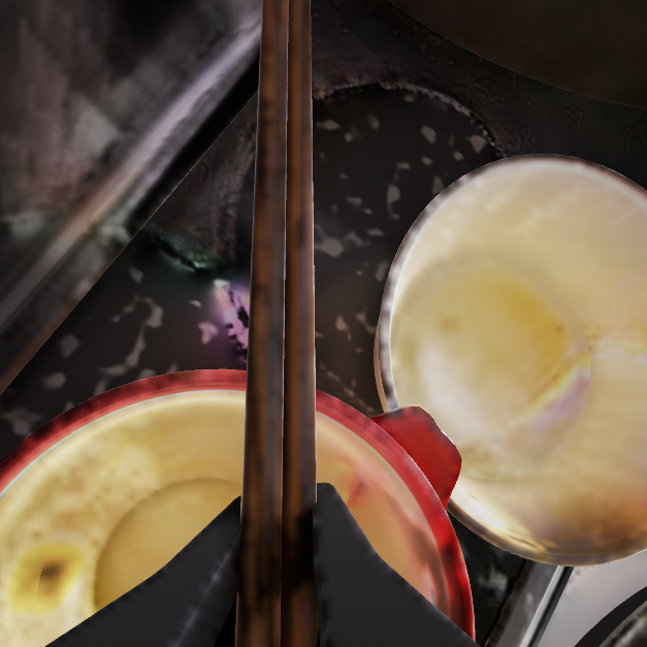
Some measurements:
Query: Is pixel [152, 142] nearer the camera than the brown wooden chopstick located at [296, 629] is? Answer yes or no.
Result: No.
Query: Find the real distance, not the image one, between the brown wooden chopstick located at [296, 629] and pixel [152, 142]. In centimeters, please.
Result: Roughly 16.4 centimeters.
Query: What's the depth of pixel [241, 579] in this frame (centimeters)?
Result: That's 9.0 centimeters.
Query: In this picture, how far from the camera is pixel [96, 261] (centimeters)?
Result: Approximately 18.3 centimeters.
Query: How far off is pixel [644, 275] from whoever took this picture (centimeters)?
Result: 20.7 centimeters.
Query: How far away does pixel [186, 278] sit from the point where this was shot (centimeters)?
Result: Depth: 21.2 centimeters.
